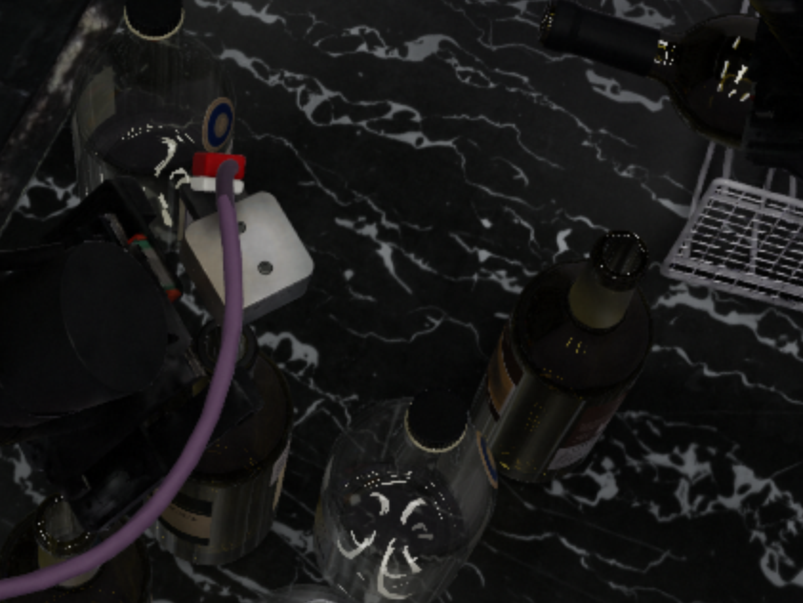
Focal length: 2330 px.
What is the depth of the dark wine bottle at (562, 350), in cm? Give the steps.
Real span ≈ 7.2 cm
Edge pixels: (507, 322), (632, 385)
Span in the image = √((632 − 507)² + (385 − 322)²) = 140 px
Depth = focal length × real span / span in the image = 2330 × 7.2 / 140 = 119.8 cm
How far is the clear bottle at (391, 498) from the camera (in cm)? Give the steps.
Real span ≈ 8.8 cm
Edge pixels: (326, 459), (472, 547)
Span in the image = √((472 − 326)² + (547 − 459)²) = 170 px
Depth = focal length × real span / span in the image = 2330 × 8.8 / 170 = 120.6 cm
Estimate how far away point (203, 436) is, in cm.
83.0
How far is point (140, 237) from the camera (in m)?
0.963
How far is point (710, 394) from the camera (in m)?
1.399
